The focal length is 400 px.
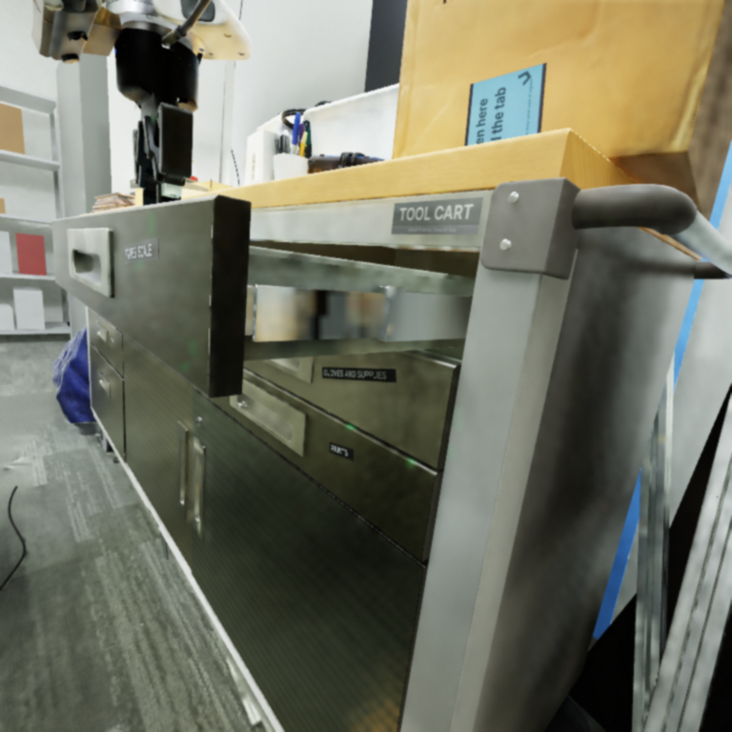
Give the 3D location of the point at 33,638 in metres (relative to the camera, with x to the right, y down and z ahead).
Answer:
(-0.735, 0.602, 0.884)

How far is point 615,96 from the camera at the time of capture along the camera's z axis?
11.40 inches

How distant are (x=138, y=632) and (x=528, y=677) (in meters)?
0.873

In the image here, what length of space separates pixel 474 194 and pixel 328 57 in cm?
181.7

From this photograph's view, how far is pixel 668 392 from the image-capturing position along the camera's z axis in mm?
734

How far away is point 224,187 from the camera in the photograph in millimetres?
994

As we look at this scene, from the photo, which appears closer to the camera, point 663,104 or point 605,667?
point 663,104

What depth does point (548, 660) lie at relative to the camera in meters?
0.550

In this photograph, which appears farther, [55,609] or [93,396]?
[93,396]

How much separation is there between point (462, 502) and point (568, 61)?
0.353 m

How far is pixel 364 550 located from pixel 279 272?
31.4cm

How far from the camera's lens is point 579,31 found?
11.81 inches

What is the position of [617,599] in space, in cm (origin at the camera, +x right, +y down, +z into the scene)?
(63.0, 58.7, 100.3)

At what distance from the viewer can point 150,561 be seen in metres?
1.135

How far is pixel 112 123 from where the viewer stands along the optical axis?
1695mm

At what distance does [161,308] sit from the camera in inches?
8.81

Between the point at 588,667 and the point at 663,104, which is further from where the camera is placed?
the point at 588,667
